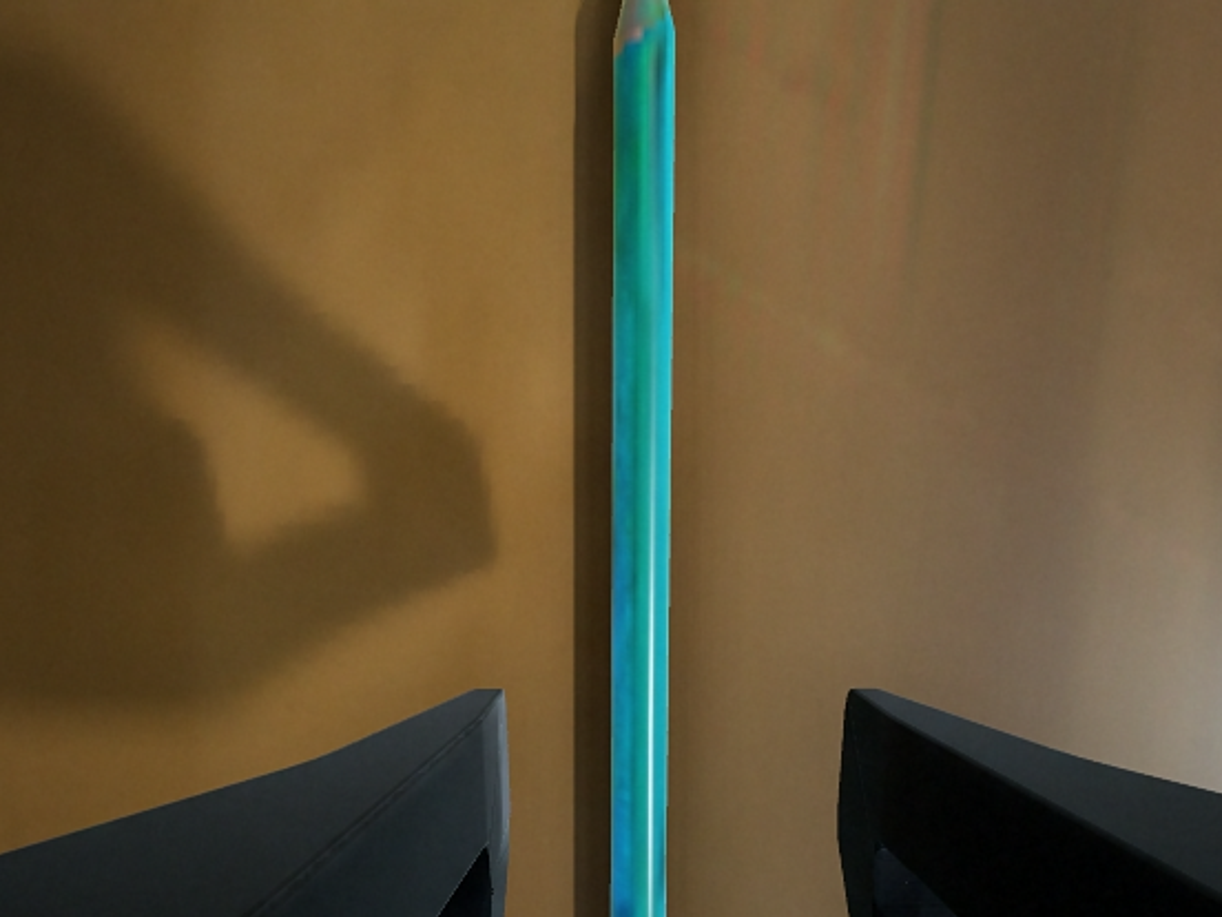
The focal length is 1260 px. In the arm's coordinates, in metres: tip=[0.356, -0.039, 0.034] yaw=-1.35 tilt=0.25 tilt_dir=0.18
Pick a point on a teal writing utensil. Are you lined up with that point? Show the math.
Teal writing utensil: pixel (638, 565)
Going straight down, the gripper lands at: (658, 662)
Error right in the picture ≈ -0.002 m
Error up in the picture ≈ 0.012 m
Picture right, in the arm's axes = (cos(yaw), sin(yaw)) = (cos(-1.35), sin(-1.35)) = (0.219, -0.976)
Picture up, in the arm's axes = (-sin(yaw), cos(yaw)) = (0.976, 0.219)
Move = error right * picture right + error up * picture up = -0.002 * (0.219, -0.976) + 0.012 * (0.976, 0.219) = (0.011, 0.005) m
New position = tip + move = (0.356, -0.039) + (0.011, 0.005) = (0.367, -0.034) m
Length of the move = sqrt(0.011^2 + 0.005^2) = 0.012 m
Lined up (within 0.02 m)? 0.012 < 0.02, so yes
